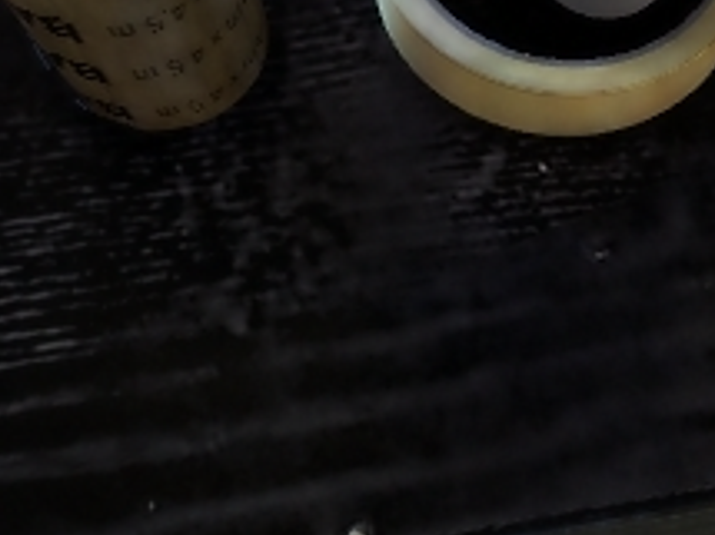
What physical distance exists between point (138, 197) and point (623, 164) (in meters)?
0.12

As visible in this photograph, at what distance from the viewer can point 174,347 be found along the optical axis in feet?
0.99

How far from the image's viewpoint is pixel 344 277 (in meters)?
0.30

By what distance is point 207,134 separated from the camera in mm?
316

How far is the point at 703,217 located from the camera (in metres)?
0.30

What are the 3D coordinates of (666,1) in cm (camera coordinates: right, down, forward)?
(7.8, -6.7, 31.8)

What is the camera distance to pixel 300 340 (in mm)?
299

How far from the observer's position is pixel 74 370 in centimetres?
30.1

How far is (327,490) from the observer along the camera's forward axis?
0.29 metres

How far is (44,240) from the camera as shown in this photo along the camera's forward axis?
311mm

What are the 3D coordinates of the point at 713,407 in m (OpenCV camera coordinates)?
(0.080, 0.031, 0.287)

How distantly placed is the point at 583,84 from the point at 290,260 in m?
0.08

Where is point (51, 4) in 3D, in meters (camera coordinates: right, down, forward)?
(-0.059, -0.051, 0.257)

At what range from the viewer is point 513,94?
29.2 centimetres
